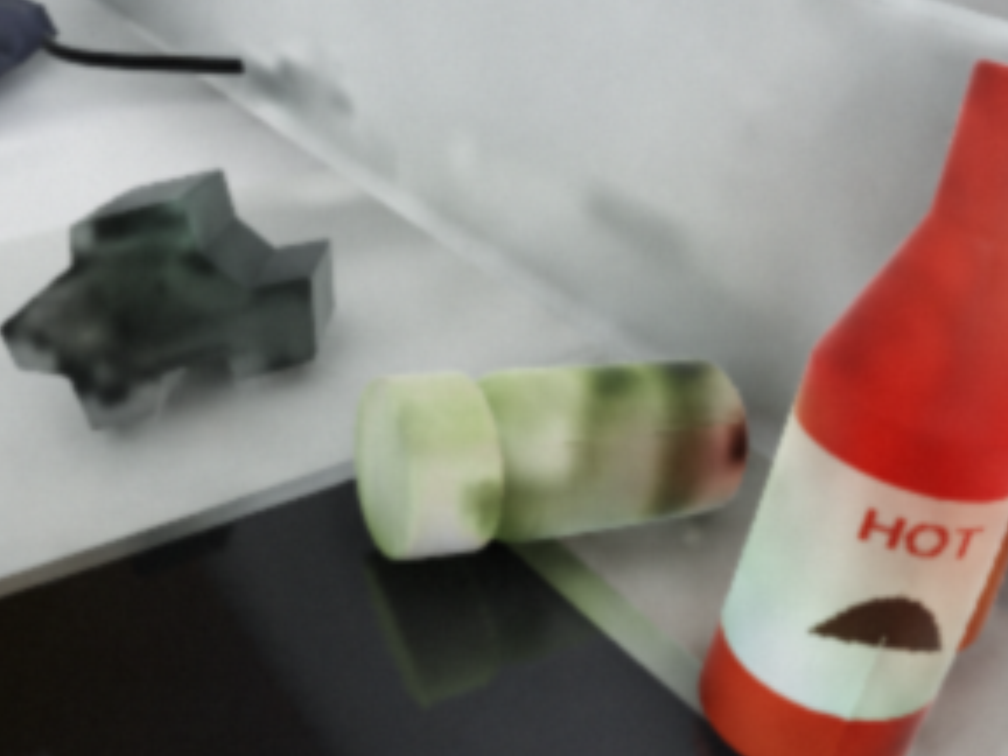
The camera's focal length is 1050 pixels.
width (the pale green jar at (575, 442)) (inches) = 1.2
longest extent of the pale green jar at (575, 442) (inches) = 2.8
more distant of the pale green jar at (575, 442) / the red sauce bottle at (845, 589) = pale green jar
